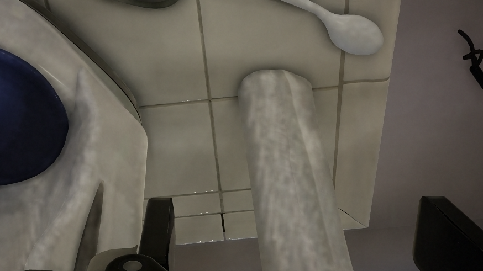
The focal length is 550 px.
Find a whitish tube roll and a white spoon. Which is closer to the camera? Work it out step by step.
Whitish tube roll: at (308, 268), depth ≈ 30.0 cm
White spoon: at (355, 36), depth ≈ 42.2 cm
Comparison: 30.0 < 42.2
Closer to the camera: whitish tube roll
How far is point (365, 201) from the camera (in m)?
0.56
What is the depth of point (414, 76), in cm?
155.6
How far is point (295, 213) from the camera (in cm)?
33.0
